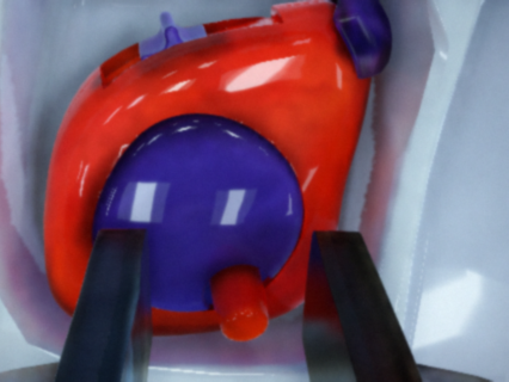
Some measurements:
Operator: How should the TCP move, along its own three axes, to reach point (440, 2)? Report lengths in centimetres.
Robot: right 2.9 cm; up 4.0 cm; forward 1.0 cm
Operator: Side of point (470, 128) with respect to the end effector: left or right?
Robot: right
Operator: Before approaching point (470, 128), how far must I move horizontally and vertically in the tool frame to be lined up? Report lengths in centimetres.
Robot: right 3.9 cm; up 1.8 cm
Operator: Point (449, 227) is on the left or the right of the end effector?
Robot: right
